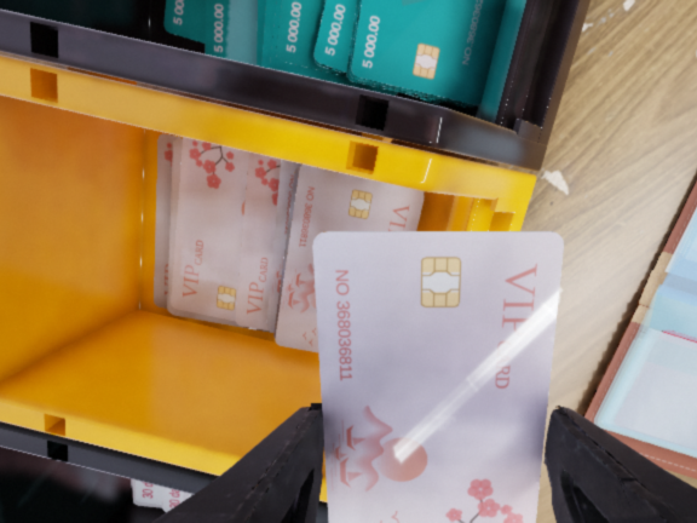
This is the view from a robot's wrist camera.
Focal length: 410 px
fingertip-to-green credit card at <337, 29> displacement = 3cm left, 10cm up, 10cm forward
